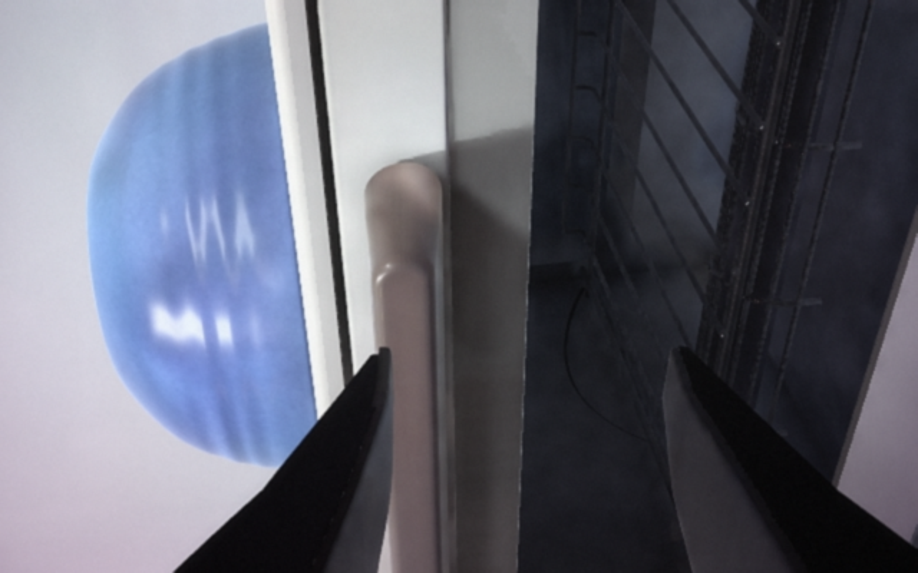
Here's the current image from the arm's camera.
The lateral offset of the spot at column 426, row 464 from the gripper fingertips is 17 mm to the left.
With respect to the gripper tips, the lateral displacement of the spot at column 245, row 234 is 62 mm to the left.
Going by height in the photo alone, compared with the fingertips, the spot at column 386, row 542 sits lower.
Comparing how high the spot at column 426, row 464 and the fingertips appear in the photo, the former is lower.
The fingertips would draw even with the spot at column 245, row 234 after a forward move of 100 mm.
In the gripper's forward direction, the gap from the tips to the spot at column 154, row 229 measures 106 mm.
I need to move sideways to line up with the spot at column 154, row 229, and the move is 85 mm to the left.
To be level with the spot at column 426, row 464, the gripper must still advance 35 mm.
